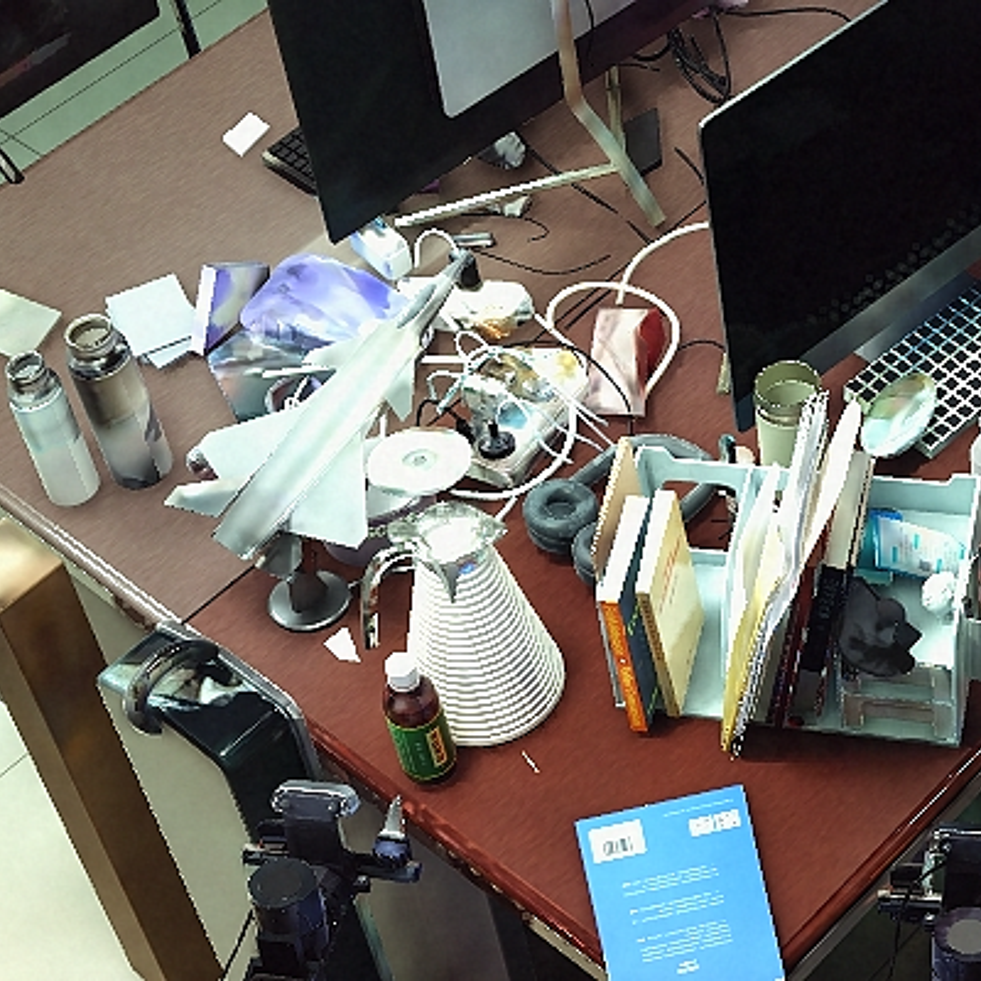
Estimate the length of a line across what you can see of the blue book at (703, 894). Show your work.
True size ≈ 16.5 cm
Edges: (595, 918), (762, 882)
Size in the image = √((762 − 595)² + (918 − 882)²) = 171 px
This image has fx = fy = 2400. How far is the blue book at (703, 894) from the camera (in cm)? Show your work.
Distance = focal length × true size / size in the image = 2400 × 16.5 / 171 = 231.6 cm
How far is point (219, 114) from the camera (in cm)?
324.8
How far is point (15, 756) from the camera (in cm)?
351.5
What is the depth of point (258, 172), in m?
3.155
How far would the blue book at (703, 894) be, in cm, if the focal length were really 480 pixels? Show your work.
Distance = focal length × true size / size in the image = 480 × 16.5 / 171 = 46.3 cm
